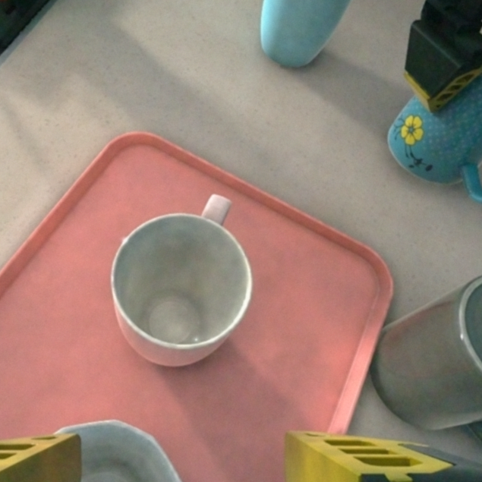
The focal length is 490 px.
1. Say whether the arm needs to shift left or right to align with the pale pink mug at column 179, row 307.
left
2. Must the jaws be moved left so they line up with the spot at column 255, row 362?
no
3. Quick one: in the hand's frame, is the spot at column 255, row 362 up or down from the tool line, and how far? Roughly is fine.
down: 2 in
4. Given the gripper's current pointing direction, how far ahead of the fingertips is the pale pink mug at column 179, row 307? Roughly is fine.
9 in
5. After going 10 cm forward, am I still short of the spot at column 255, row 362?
yes
